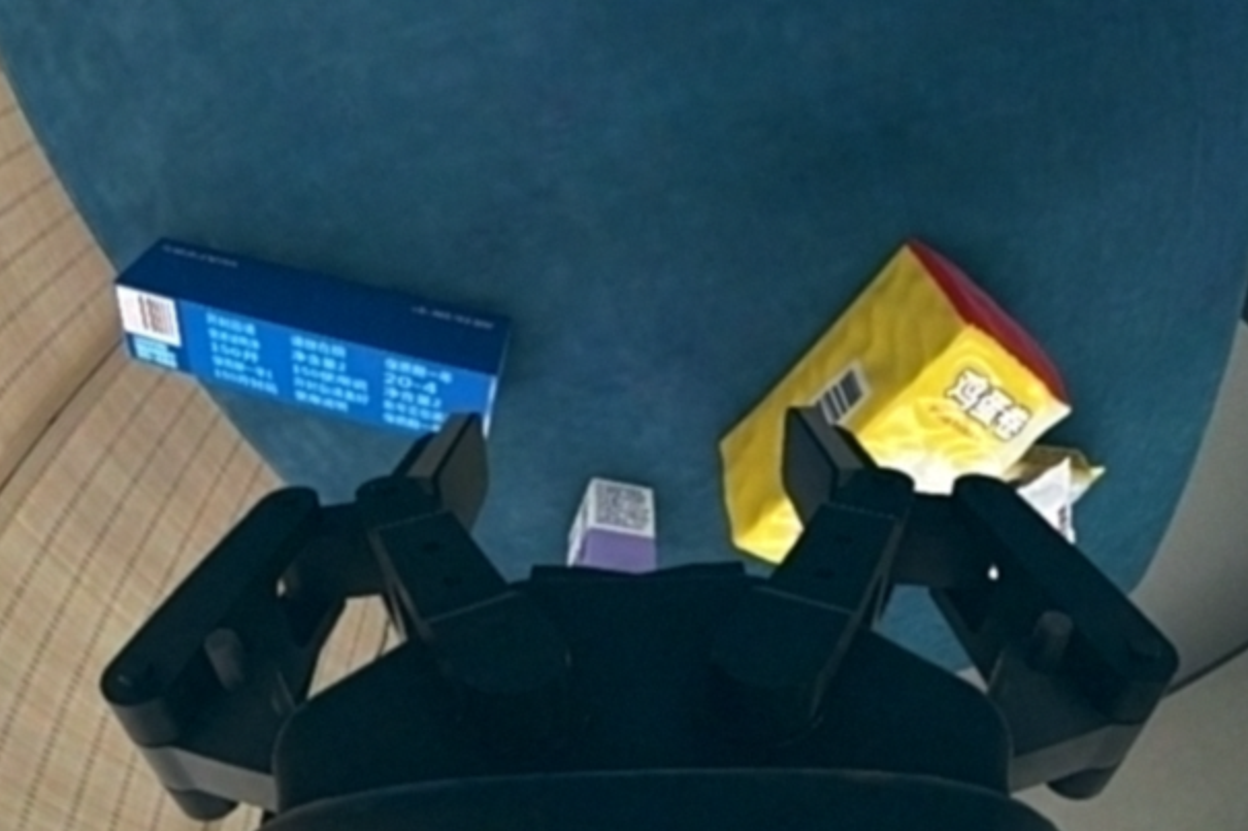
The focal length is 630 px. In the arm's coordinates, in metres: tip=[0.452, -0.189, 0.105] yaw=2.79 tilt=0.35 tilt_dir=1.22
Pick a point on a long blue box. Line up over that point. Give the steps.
Long blue box: pixel (275, 351)
Where the gripper would land: (629, 198)
Gap right in the picture ≈ -0.169 m
Gap up in the picture ≈ -0.046 m
Picture right, in the arm's axes = (cos(yaw), sin(yaw)) = (cos(2.79), sin(2.79)) = (-0.939, 0.344)
Picture up, in the arm's axes = (-sin(yaw), cos(yaw)) = (-0.344, -0.939)
Move = gap right · picture right + gap up · picture up = -0.169 · (-0.939, 0.344) + (-0.046) · (-0.344, -0.939) = (0.175, -0.015) m
Target = tip + move = (0.452, -0.189) + (0.175, -0.015) = (0.627, -0.204) m
Length of the move = √(0.175² + (-0.015)²) = 0.176 m
Already lined up (within 0.02 m)? 0.176 ≥ 0.02, so no
